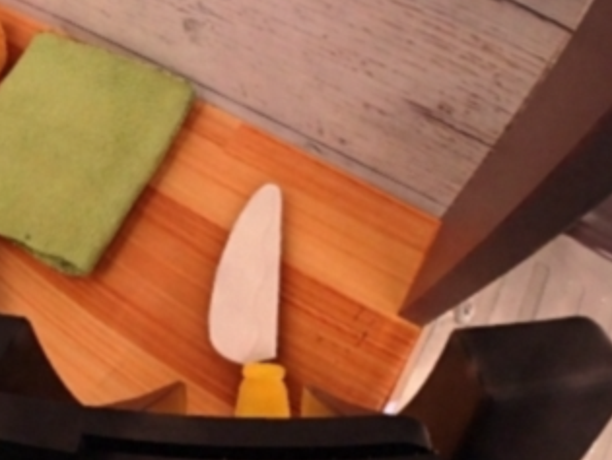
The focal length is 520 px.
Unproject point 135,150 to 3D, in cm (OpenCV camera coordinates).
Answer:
(-7.4, -3.4, 21.3)

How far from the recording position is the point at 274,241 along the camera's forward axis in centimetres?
20.5

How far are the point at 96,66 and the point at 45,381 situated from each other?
213 mm

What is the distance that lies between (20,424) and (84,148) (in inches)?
7.82

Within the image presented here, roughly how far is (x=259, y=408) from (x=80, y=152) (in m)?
0.133

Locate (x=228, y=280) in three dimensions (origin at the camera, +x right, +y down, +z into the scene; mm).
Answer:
(-30, 20, 199)

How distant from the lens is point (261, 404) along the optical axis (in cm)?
17.4

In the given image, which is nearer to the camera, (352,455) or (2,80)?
(352,455)

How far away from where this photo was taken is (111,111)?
220 mm

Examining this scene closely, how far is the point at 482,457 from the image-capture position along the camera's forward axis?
0.051 metres

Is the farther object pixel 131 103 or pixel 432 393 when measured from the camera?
pixel 131 103

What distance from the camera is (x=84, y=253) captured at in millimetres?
194

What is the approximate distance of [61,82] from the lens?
0.224 m

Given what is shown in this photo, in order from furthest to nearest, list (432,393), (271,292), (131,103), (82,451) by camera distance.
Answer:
(131,103), (271,292), (432,393), (82,451)

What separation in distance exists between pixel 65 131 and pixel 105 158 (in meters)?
0.027

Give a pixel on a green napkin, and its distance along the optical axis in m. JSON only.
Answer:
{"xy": [67, 185], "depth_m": 0.206}

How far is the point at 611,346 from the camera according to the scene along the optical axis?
50mm

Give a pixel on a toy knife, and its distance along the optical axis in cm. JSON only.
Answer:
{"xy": [245, 321], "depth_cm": 19.2}

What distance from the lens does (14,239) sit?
0.199 meters
